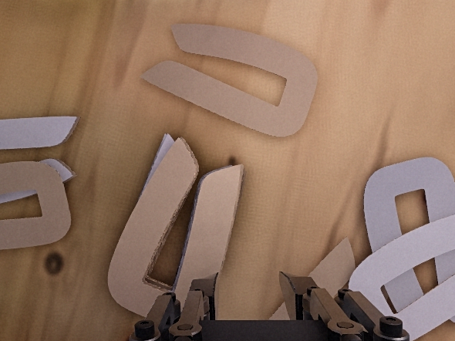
Going by the hand-eye camera, the hand must shift toward point x=433, y=42 up.
Lining my fingers up with point x=36, y=195 takes a sideways move of 6.4 inches left.
To be in line with point x=433, y=42, the fingertips should slide 5.2 inches right.
Point x=343, y=30 lies to the gripper's right.
The camera sees point x=343, y=30 at a depth of 10.3 inches.
In the gripper's forward direction, the gap from the tips to point x=36, y=195 measures 1.7 inches.
From the lens, point x=433, y=42 is about 10.1 inches away.
